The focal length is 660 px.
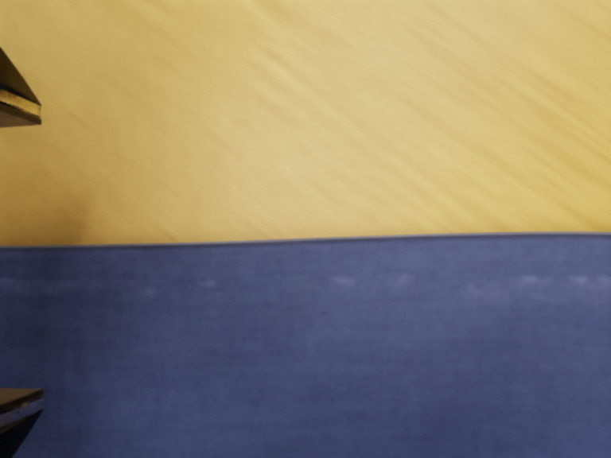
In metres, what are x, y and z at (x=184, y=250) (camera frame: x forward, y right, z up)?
(0.191, -0.035, -0.006)

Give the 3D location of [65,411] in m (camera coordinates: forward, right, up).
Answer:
(0.190, -0.069, -0.052)

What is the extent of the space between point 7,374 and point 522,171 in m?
0.16

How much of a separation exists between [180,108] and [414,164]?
70 mm

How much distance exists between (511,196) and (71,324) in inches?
5.12

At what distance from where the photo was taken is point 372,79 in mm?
188

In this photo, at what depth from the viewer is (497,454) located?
172 mm

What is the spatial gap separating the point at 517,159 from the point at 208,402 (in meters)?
0.11

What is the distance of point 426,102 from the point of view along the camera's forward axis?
0.608ft

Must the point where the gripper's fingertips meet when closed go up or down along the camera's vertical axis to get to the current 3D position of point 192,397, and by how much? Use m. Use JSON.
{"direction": "down", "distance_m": 0.040}

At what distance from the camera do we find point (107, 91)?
0.655 feet

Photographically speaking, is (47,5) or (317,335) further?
(47,5)

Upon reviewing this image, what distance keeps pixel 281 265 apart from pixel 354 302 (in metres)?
0.02

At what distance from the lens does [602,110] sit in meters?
0.18

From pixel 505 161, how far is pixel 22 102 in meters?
0.12

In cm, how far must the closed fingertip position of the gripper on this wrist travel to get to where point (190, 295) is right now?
5.0

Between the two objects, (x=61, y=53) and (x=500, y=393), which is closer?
(x=500, y=393)

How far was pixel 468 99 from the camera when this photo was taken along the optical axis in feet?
0.60

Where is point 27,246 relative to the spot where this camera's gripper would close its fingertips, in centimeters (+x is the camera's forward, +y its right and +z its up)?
(3.6, -0.9, 0.2)

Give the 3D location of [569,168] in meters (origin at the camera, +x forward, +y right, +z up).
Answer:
(0.179, 0.071, 0.016)

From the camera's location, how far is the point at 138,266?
0.19 m

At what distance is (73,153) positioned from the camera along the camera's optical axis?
200 millimetres

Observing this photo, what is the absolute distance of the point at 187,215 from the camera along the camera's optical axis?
0.19 m
